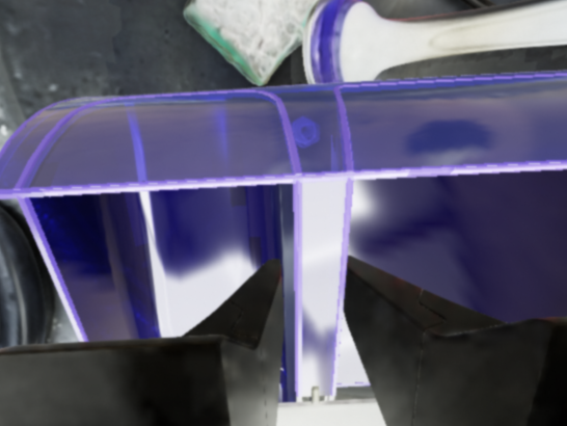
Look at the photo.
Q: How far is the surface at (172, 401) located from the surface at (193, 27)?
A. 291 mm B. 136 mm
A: A
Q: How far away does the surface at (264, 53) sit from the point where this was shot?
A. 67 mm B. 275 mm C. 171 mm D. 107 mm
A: B
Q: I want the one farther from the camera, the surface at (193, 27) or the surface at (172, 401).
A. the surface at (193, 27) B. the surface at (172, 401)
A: A
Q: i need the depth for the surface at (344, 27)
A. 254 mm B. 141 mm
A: A
